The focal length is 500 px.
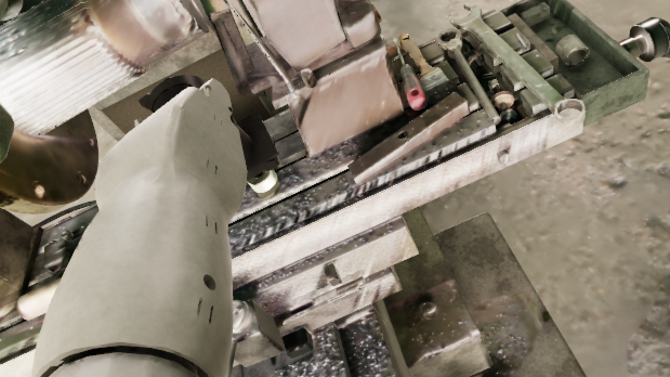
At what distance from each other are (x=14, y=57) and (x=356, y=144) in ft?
1.420

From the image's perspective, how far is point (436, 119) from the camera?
26.48 inches

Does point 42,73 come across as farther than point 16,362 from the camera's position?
No

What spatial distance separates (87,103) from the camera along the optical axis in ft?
2.077

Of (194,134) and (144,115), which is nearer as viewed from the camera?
(194,134)

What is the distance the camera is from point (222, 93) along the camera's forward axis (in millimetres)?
504

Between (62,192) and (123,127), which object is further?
(123,127)

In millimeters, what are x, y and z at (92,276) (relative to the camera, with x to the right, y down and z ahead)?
(-129, 47, 269)

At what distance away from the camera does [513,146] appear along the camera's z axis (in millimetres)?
669

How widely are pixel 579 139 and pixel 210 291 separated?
1.776 meters

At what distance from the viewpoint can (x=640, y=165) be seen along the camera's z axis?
1640 millimetres

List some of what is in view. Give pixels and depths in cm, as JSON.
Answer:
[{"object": "red handled screwdriver", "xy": [417, 94], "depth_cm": 71.0}, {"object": "long ring spanner", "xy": [451, 46], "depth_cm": 77.0}, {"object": "metal collar", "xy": [578, 49], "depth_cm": 70.1}, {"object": "metal bar", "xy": [401, 146], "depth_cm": 67.3}]

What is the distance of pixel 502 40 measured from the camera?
2.396 ft

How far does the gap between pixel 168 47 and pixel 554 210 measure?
4.660ft

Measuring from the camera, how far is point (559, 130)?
0.668 meters

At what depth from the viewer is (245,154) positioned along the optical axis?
0.605 meters

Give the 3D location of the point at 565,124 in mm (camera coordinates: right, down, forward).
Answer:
(279, -78, 608)

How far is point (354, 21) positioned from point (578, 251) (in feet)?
4.059
